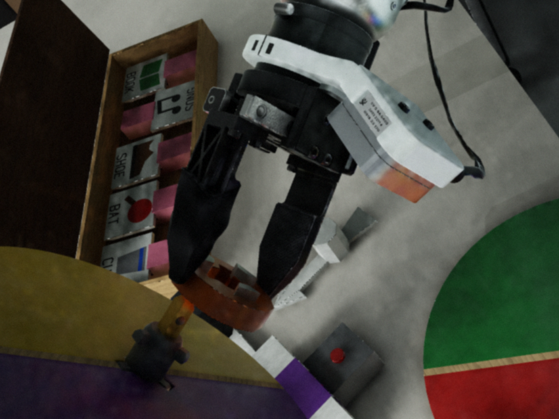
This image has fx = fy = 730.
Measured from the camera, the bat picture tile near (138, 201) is 59.9 centimeters away.
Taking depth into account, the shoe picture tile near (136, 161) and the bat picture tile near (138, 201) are 4.5 centimeters apart.
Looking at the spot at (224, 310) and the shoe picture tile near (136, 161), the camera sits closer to the spot at (224, 310).
